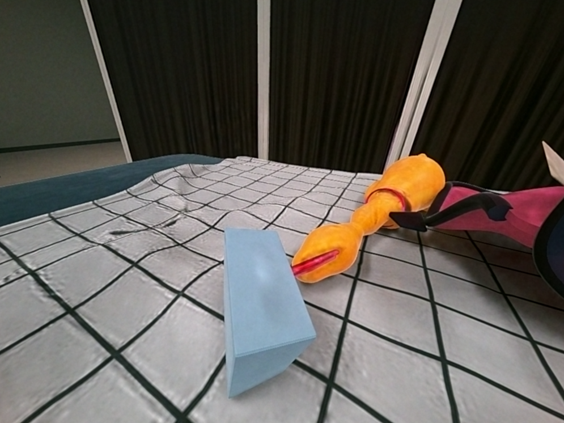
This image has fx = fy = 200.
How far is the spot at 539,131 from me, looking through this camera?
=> Close to 43.6 cm.
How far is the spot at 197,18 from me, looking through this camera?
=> Close to 63.3 cm.
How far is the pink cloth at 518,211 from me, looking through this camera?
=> Close to 8.7 cm.
